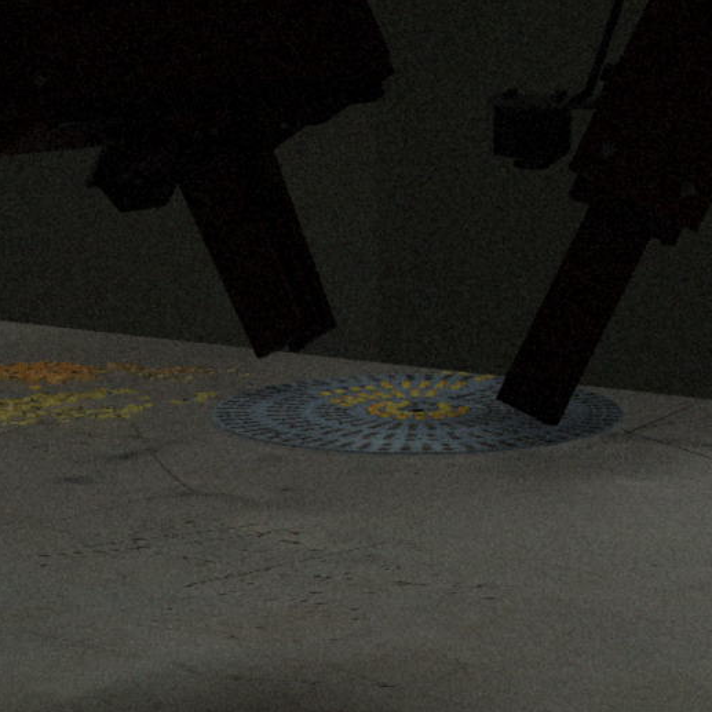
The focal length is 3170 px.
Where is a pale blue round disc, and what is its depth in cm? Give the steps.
Position in the image: (408, 422)
Endpoints: (209, 413), (623, 413)
Span in the image = 623 - 209 = 414 px
Real span ≈ 13.9 cm
Distance = focal length * real span / span in the image = 3170 * 13.9 / 414 = 106.4 cm
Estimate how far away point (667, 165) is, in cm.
95.0
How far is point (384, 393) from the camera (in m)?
1.103
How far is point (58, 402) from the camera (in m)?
1.088
